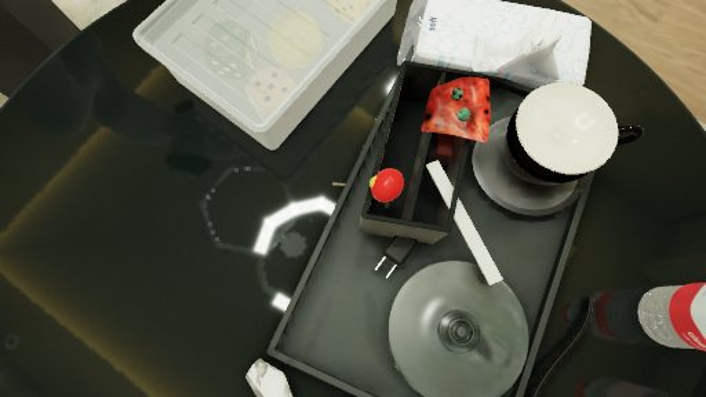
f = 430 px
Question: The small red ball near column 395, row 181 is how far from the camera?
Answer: The small red ball near column 395, row 181 sits about 38.2 cm away.

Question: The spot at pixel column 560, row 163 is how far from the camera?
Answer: The spot at pixel column 560, row 163 sits about 39.5 cm away.

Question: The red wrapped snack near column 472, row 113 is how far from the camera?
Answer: The red wrapped snack near column 472, row 113 sits about 41.1 cm away.

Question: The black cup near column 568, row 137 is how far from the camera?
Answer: The black cup near column 568, row 137 sits about 41.4 cm away.

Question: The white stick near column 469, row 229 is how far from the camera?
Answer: The white stick near column 469, row 229 sits about 39.6 cm away.

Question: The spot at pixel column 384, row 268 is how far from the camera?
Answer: The spot at pixel column 384, row 268 sits about 46.1 cm away.

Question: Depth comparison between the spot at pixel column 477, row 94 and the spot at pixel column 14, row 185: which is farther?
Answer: The spot at pixel column 14, row 185.

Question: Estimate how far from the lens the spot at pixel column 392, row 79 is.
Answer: Close to 52.7 cm.

